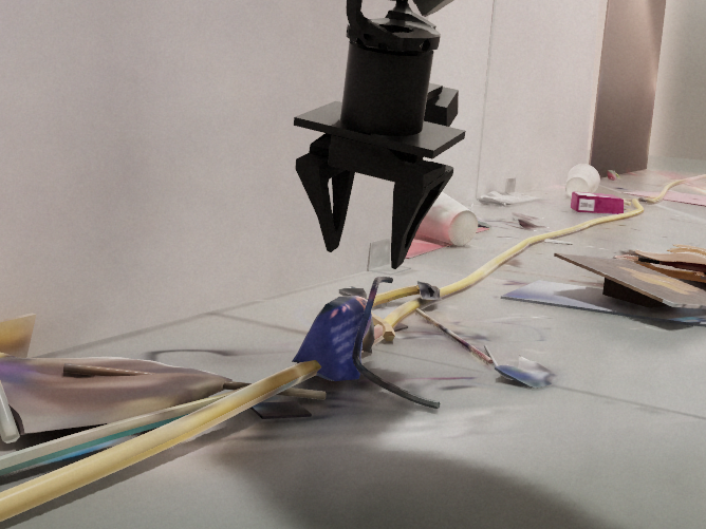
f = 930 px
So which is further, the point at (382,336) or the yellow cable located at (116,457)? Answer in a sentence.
That's the point at (382,336).
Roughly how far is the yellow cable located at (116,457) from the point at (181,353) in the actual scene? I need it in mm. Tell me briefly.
About 239 millimeters.
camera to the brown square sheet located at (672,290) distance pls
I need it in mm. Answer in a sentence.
It's 982 millimeters away.
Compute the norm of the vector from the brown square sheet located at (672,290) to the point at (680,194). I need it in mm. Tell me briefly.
About 1419 millimeters, straight-line.
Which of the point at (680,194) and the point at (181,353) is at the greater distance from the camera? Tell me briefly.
The point at (680,194), by depth.
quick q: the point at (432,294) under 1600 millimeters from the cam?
Yes.
